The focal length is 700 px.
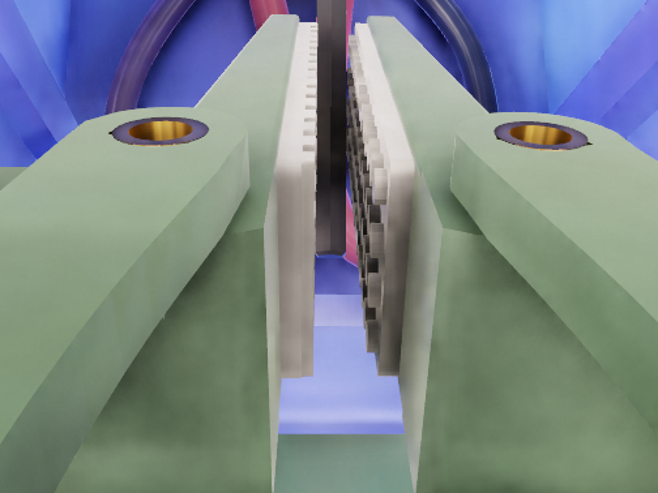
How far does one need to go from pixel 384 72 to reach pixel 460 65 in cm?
7.2

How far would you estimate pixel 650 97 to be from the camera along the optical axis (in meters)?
0.10

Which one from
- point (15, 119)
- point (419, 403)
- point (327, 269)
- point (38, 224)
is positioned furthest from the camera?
point (327, 269)

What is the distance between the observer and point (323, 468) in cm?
13.6

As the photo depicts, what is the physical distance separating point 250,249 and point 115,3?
133 mm

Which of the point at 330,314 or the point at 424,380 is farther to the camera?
the point at 330,314

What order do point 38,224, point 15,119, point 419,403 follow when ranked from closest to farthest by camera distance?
point 38,224
point 419,403
point 15,119

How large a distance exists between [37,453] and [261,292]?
0.079 ft

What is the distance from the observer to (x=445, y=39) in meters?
0.16

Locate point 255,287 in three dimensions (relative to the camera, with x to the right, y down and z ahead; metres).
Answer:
(-0.005, 0.003, 0.045)

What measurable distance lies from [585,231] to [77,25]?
0.15 m

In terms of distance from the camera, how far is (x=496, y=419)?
0.05m

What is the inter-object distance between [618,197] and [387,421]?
0.266 feet

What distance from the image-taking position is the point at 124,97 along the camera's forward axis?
0.473 feet

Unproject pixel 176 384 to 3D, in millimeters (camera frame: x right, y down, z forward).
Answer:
(-10, 9, 47)

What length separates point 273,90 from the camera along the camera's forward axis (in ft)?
0.24

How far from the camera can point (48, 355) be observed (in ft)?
0.08

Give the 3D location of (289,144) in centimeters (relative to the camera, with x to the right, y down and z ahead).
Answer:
(-0.3, -0.9, 6.0)

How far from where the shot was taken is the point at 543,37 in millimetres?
157

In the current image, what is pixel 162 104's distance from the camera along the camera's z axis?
15.2cm

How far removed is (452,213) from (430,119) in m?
0.02

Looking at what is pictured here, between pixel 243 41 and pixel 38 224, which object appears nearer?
pixel 38 224

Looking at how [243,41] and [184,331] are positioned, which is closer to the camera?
[184,331]
